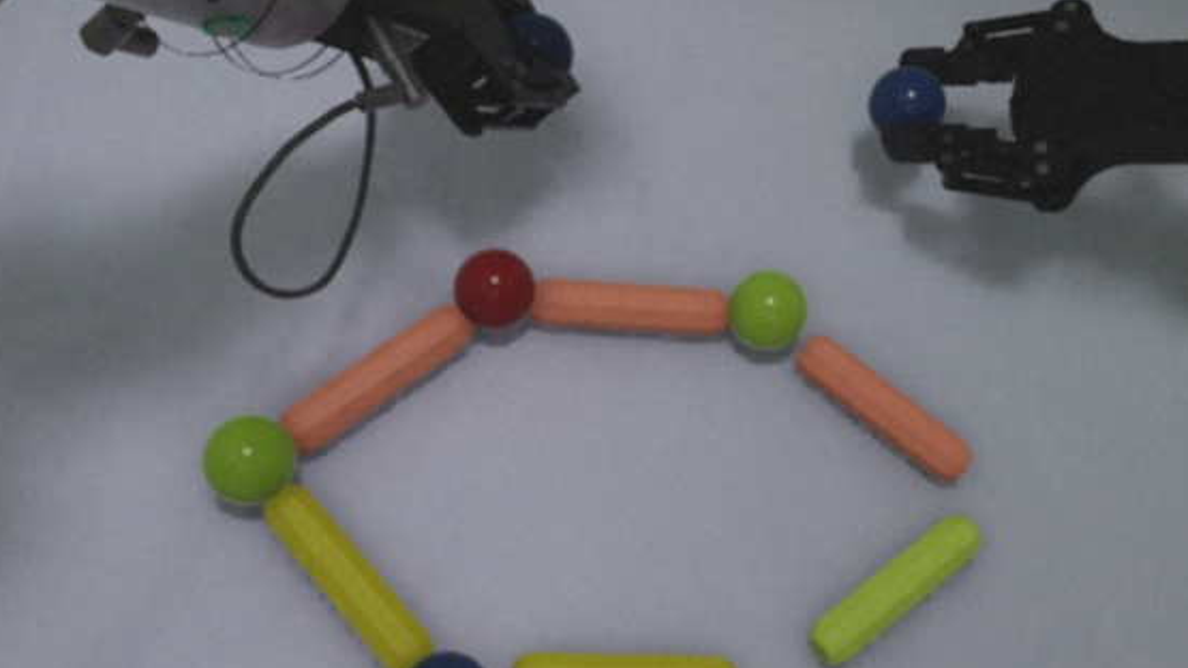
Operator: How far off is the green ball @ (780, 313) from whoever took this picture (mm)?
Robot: Close to 522 millimeters.
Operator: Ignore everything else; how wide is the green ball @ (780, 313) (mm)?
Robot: 33 millimeters
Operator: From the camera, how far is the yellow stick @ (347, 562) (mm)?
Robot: Roughly 466 millimeters from the viewpoint.
